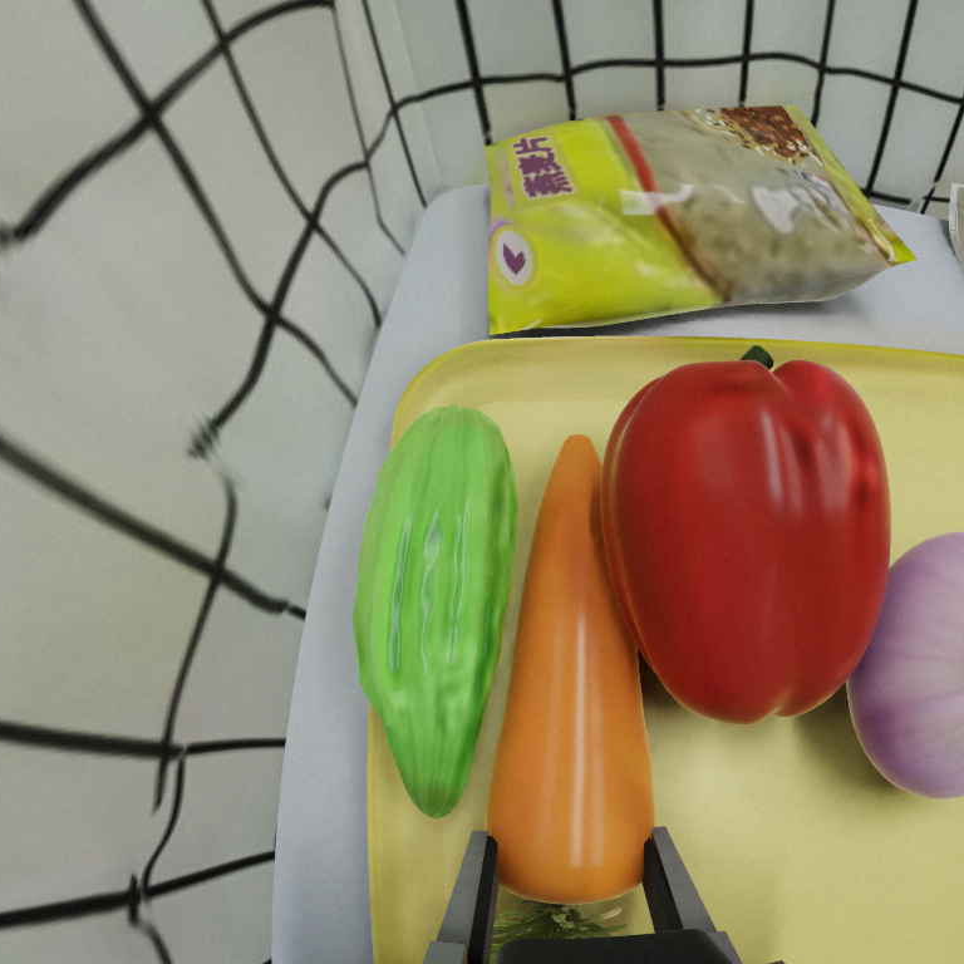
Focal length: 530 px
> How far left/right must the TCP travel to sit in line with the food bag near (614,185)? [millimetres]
Right 23 millimetres
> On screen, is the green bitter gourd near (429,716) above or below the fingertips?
Above
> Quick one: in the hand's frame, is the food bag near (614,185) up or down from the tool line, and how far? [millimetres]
Up 224 millimetres
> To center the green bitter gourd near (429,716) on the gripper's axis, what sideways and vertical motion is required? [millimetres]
Left 35 millimetres, then up 39 millimetres
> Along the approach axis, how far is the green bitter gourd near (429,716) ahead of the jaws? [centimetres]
0.6 centimetres
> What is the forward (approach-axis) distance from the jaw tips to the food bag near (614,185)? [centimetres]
7.5 centimetres
